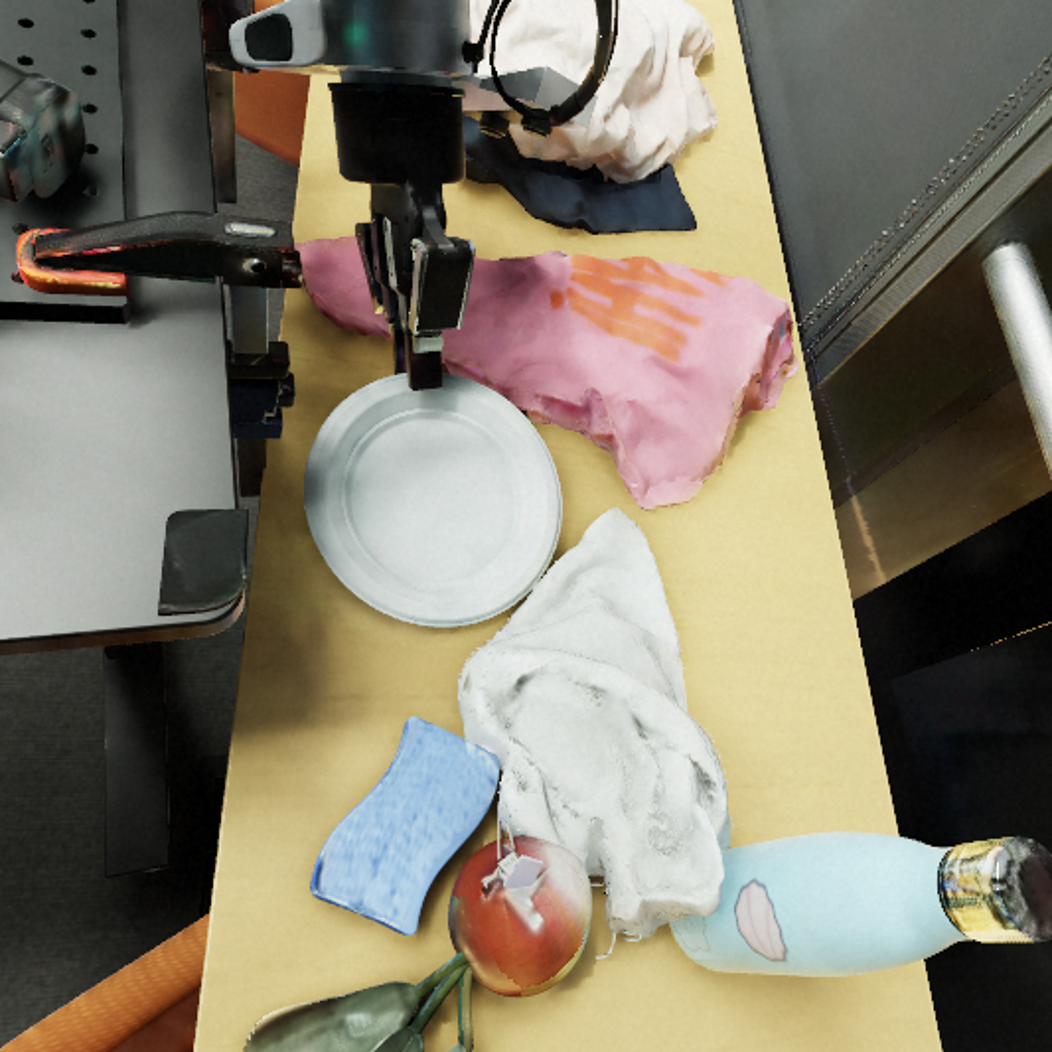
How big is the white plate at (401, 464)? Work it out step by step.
Physical span ≈ 17.2 cm
Edge pixels: (339, 404), (526, 591)
Span in the image = sqrt((526 - 339)^2 + (591 - 404)^2) = 264 px
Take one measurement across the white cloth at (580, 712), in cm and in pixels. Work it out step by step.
Physical span ≈ 22.9 cm
Edge pixels: (538, 582), (654, 933)
Span in the image = sqrt((654 - 538)^2 + (933 - 582)^2) = 370 px
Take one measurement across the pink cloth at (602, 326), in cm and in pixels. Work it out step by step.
Physical span ≈ 22.6 cm
Edge pixels: (503, 257), (737, 421)
Span in the image = sqrt((737 - 503)^2 + (421 - 257)^2) = 286 px
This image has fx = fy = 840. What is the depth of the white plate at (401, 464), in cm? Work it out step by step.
Depth = focal length * physical span / span in the image = 840 * 17.2 / 264 = 54.7 cm
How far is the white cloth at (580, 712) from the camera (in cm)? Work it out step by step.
Depth = focal length * physical span / span in the image = 840 * 22.9 / 370 = 52.0 cm
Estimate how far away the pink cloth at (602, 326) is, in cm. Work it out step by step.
Depth = focal length * physical span / span in the image = 840 * 22.6 / 286 = 66.4 cm
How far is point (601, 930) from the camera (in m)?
0.508
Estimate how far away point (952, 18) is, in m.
0.729
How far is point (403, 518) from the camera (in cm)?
55.6
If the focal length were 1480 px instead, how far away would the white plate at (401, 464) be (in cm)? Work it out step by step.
Depth = focal length * physical span / span in the image = 1480 * 17.2 / 264 = 96.4 cm
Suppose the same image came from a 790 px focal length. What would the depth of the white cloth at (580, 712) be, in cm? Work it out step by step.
Depth = focal length * physical span / span in the image = 790 * 22.9 / 370 = 48.9 cm
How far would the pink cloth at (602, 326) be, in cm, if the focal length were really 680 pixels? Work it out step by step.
Depth = focal length * physical span / span in the image = 680 * 22.6 / 286 = 53.7 cm
